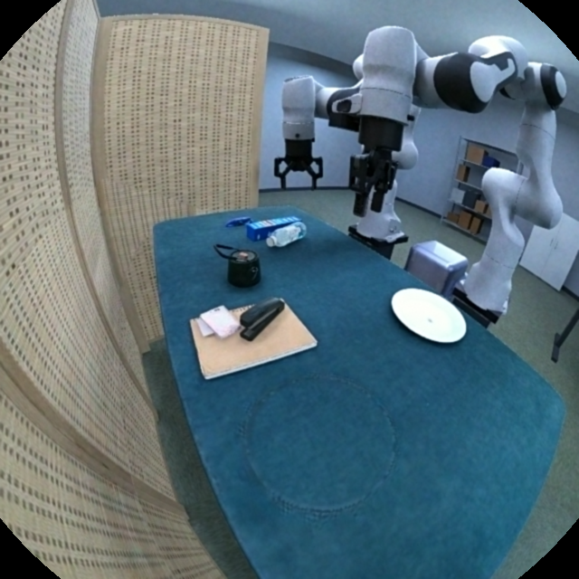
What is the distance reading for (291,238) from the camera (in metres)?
0.823

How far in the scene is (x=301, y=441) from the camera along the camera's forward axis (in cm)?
31.2

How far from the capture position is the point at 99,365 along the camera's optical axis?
0.502 metres

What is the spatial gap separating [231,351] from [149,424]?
0.712 m

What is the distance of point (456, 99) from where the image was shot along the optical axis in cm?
23.2

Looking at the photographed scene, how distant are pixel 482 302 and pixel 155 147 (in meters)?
1.317

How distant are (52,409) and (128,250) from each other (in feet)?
3.053

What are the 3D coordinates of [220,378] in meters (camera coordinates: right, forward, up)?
(-0.114, 0.391, -0.147)

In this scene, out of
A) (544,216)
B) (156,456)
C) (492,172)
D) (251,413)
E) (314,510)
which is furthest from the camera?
(156,456)

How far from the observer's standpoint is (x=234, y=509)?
0.221m

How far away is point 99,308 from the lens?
61.0 cm

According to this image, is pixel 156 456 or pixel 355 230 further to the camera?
pixel 355 230

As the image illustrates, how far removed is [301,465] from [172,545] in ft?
1.563

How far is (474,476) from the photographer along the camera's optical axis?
9.40 inches

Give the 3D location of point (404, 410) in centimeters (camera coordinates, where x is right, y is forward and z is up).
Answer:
(18.9, 35.5, -19.8)

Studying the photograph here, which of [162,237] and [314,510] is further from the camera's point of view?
[162,237]

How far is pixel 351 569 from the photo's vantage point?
0.513ft
